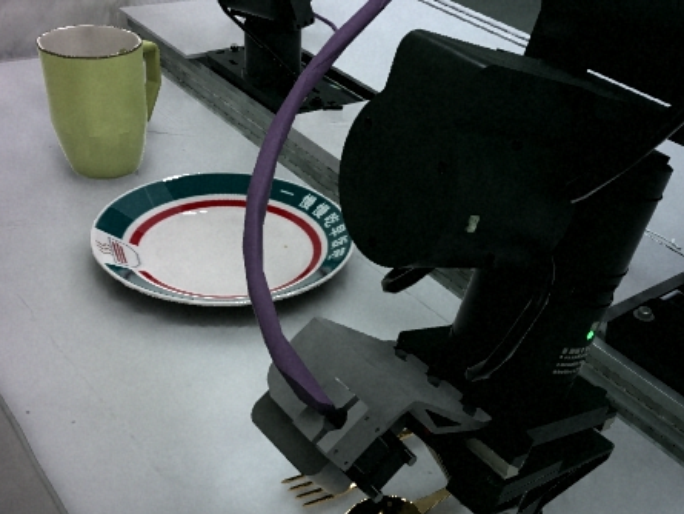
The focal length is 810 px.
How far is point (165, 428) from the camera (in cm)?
48.9
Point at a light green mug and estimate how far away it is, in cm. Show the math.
Position in the image: (119, 114)
Endpoints: (93, 24), (122, 176)
Apparent size = √((122 − 93)² + (176 − 24)²) = 155 px
Physical size ≈ 13.4 cm
Depth = focal length × physical size / apparent size = 810 × 13.4 / 155 = 70.0 cm
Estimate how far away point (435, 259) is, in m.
0.249
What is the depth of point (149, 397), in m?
0.509
